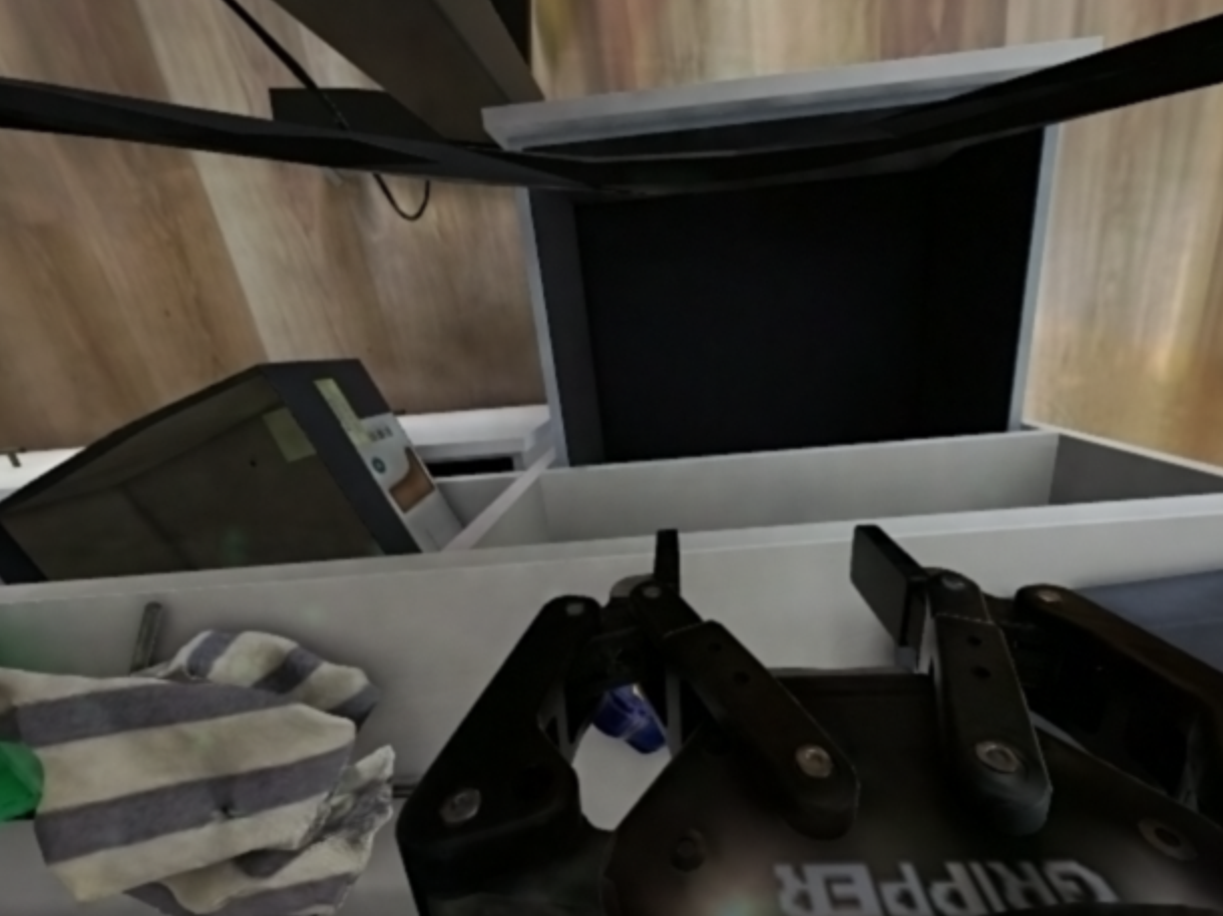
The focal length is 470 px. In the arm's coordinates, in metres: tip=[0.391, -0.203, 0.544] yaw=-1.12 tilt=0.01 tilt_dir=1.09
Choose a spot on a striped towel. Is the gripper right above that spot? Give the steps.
Striped towel: pixel (251, 816)
Going straight down, the gripper lands at: (696, 384)
Error right in the image ≈ -0.243 m
Error up in the image ≈ -0.150 m
Image right, in the arm's axes = (cos(yaw), sin(yaw)) = (cos(-1.12), sin(-1.12)) = (0.436, -0.900)
Image up, in the arm's axes = (-sin(yaw), cos(yaw)) = (0.900, 0.436)
Move = error right × image right + error up × image up = -0.243 × (0.436, -0.900) + (-0.150) × (0.900, 0.436) = (-0.241, 0.153) m
Target = tip + move = (0.391, -0.203) + (-0.241, 0.153) = (0.150, -0.050) m
Distance to move = √((-0.241)² + 0.153²) = 0.285 m
Lined up (within 0.02 m)? 0.285 ≥ 0.02, so no
